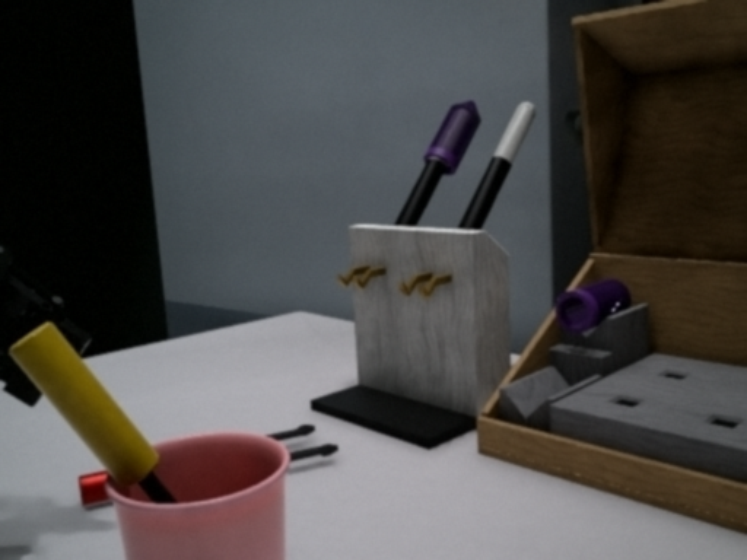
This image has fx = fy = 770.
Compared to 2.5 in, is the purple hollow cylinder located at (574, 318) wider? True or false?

False

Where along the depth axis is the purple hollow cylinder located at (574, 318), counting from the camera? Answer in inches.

20.7 in

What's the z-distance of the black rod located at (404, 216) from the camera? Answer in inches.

23.6 in

